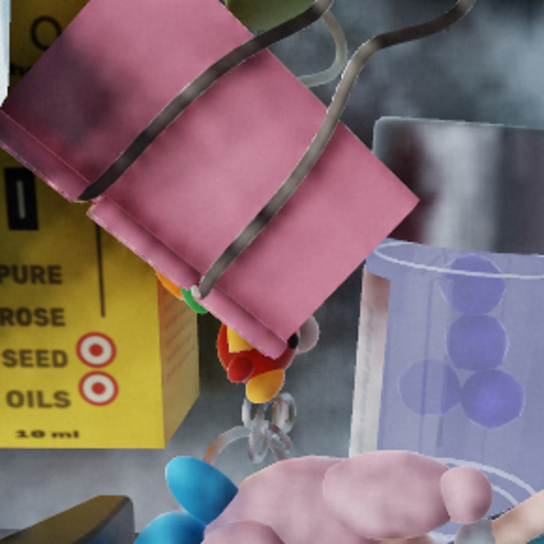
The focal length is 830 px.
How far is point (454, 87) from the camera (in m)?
0.16
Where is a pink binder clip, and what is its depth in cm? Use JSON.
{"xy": [117, 83], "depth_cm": 10.7}
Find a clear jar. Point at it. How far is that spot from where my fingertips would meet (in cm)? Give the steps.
Where the fingertips would meet: pixel (399, 543), depth ~ 10.7 cm
Clear jar: pixel (520, 214), depth ~ 12.4 cm
Forward = object depth - fingertip depth = 12.4 - 10.7 = 1.7 cm
Right of the fingertips ~ 1.9 cm
Down from the fingertips ~ -4.5 cm
Straight-line distance = sqrt(forward**2 + right**2 + down**2) = sqrt(1.7**2 + 1.9**2 + (-4.5)**2) = 5.2 cm
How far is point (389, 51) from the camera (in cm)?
15.4
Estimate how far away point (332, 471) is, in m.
0.09
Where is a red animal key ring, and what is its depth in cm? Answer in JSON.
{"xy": [244, 362], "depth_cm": 13.5}
